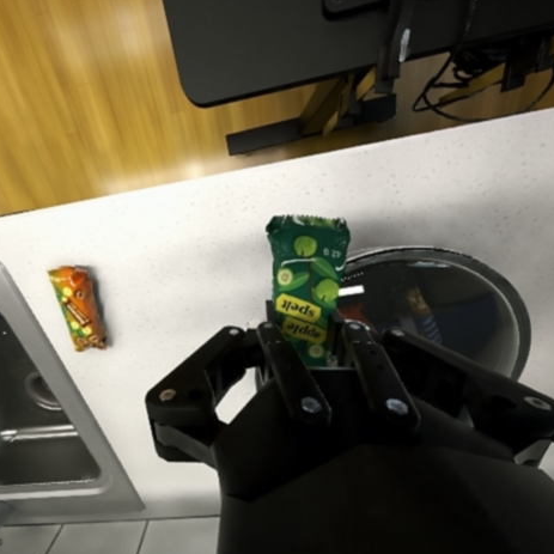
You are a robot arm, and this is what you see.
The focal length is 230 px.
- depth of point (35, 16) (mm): 778
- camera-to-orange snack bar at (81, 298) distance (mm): 237
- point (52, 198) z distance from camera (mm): 941
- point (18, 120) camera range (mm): 845
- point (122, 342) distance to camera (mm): 287
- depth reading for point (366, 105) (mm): 962
